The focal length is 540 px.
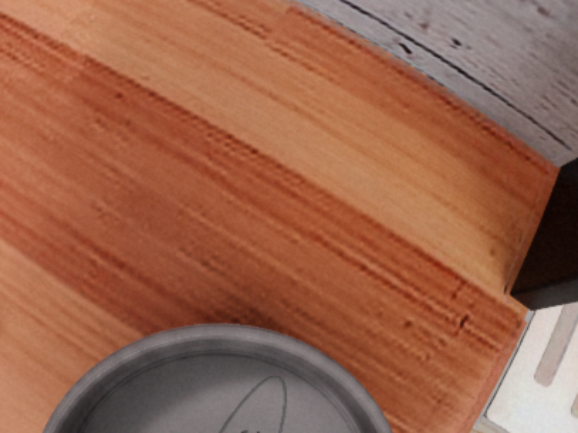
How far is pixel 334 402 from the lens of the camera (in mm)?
94

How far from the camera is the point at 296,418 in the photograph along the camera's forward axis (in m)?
0.092

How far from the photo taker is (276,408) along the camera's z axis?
0.092 metres

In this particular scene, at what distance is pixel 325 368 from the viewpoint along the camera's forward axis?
0.287ft

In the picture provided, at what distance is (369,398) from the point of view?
0.287 ft

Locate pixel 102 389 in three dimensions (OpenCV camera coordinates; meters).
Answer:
(-0.032, 0.031, 0.088)

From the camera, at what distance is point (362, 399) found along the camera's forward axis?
0.286ft

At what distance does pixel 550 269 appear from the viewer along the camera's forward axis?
141 millimetres

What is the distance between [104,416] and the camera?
87mm

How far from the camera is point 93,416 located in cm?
8.7

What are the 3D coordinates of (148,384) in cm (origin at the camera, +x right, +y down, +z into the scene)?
(-2.4, 3.0, 9.0)

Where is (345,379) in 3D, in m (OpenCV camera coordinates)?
(0.010, 0.027, 0.087)
